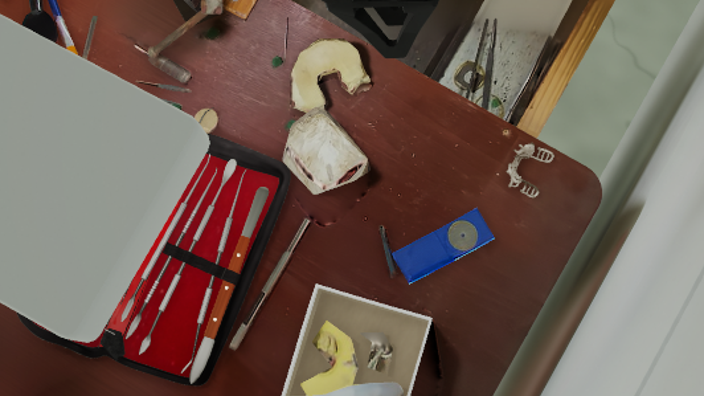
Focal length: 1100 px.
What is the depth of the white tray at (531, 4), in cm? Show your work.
True span ≈ 8.2 cm
Edges: (474, 19), (542, 57)
Span in pixels = √((542 - 474)² + (57 - 19)²) = 78 px
Depth = focal length × true span / span in pixels = 1100 × 8.2 / 78 = 115.6 cm
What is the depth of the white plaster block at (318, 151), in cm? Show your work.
True span ≈ 7.0 cm
Edges: (294, 123), (345, 183)
Span in pixels = √((345 - 294)² + (183 - 123)²) = 79 px
Depth = focal length × true span / span in pixels = 1100 × 7.0 / 79 = 97.5 cm
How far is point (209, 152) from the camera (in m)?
0.956
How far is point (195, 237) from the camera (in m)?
0.937
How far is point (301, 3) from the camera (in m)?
1.169
